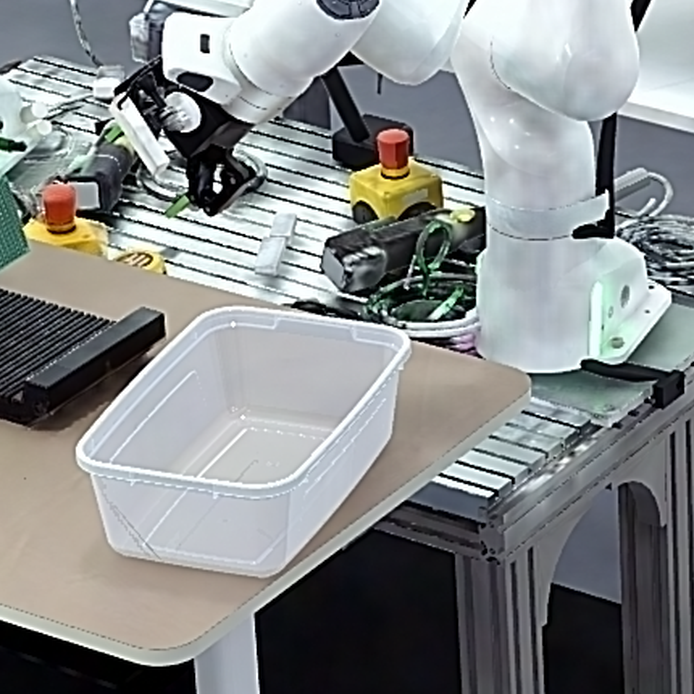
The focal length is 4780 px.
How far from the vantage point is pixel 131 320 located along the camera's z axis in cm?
458.4

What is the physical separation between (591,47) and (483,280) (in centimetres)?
33.8

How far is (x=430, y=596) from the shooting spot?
527.6 cm

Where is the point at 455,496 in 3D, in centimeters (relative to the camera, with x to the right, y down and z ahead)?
(10.6, 14.5, 464.3)

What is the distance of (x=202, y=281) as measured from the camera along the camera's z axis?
5.06 m

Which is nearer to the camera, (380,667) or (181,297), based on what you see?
(181,297)

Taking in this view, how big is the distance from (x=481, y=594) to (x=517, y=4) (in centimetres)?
57.7

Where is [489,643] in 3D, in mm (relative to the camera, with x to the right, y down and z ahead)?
(141, 291, 4695)

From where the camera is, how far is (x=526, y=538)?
467.1cm

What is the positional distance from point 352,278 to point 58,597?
86.8cm

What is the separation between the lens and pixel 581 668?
201.79 inches

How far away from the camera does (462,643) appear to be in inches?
185.73

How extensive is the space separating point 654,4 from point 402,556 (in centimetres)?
69.2

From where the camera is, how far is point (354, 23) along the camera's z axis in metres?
4.21

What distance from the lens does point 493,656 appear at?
4701mm
